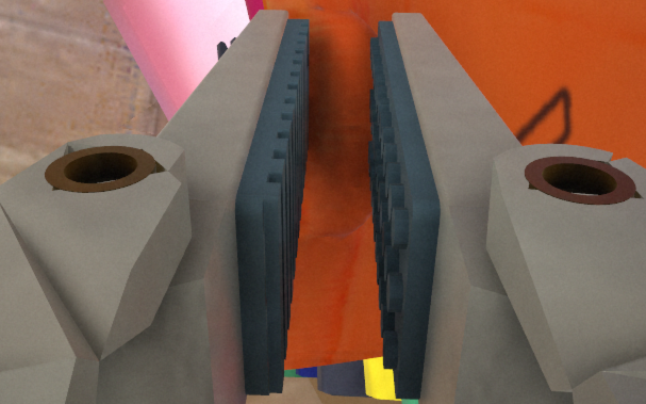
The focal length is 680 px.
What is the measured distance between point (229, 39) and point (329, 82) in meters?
0.389

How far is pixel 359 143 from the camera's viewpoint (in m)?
0.094

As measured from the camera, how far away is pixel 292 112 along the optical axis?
6.3 centimetres

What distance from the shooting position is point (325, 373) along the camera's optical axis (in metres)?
0.316

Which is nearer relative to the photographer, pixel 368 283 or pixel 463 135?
pixel 463 135

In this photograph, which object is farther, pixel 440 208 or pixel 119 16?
pixel 119 16

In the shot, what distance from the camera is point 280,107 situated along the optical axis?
0.064 meters

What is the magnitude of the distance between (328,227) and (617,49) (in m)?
0.094

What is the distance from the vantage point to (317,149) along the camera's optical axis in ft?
0.328

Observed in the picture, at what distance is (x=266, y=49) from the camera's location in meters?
0.078

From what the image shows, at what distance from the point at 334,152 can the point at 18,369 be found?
0.074 metres

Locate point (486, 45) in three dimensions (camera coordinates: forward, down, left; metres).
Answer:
(0.139, -0.032, -0.033)

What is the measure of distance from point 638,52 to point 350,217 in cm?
9.9

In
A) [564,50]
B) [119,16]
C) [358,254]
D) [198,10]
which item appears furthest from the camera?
[119,16]

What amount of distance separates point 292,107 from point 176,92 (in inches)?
22.82

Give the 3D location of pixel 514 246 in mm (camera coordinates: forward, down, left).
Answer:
(34, 2, -10)

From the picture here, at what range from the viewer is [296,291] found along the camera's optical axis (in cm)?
11.7

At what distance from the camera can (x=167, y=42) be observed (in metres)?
0.574

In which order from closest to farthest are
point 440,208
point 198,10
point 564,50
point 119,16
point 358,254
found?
point 440,208
point 358,254
point 564,50
point 198,10
point 119,16

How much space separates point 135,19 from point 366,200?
0.569 metres

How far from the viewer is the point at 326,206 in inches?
3.95

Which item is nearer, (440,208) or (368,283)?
(440,208)

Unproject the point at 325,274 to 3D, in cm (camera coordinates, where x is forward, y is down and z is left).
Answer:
(11.6, 1.2, 0.0)
